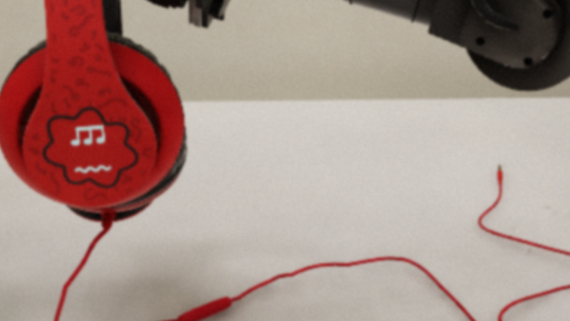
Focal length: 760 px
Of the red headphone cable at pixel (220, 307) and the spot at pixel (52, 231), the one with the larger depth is the spot at pixel (52, 231).
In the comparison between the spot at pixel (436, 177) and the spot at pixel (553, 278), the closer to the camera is the spot at pixel (553, 278).
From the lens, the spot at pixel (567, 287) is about 56.1cm away.
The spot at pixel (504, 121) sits 88.1cm from the camera.
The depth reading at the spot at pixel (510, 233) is 63.5cm.
